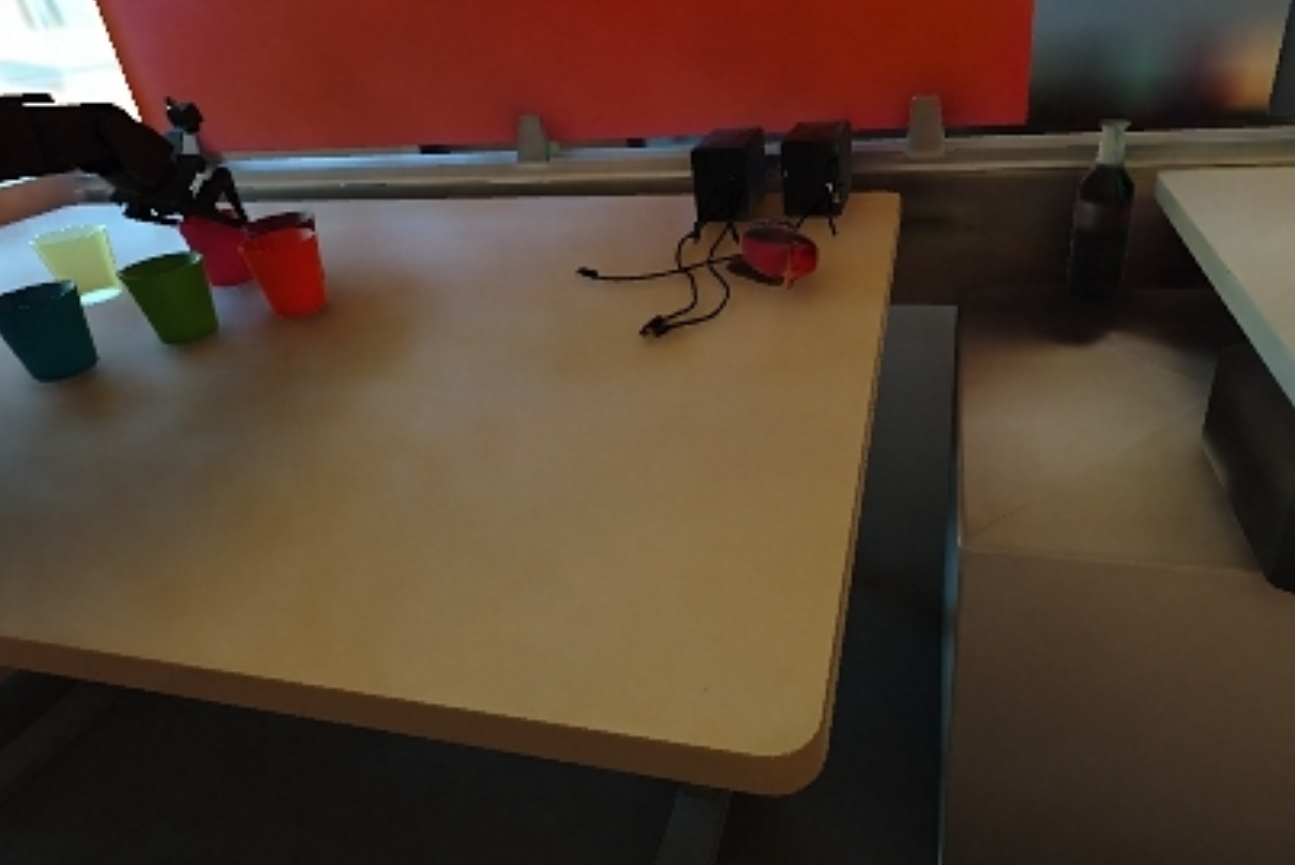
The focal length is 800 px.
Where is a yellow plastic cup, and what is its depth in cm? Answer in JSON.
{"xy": [69, 262], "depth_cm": 98.1}
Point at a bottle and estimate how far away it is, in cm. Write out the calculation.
Pixel: (1090, 255)
Edge pixels: (1091, 298), (1117, 119)
Size in the image = √((1117 - 1091)² + (298 - 119)²) = 181 px
Physical size ≈ 23.4 cm
Distance from the camera = focal length · physical size / size in the image = 800 · 23.4 / 181 = 103.4 cm
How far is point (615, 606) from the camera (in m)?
0.463
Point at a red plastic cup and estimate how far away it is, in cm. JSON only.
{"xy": [290, 271], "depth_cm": 88.3}
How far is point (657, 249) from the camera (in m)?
1.015
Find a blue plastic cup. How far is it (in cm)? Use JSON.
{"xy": [24, 316], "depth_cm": 76.8}
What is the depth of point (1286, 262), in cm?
76.1
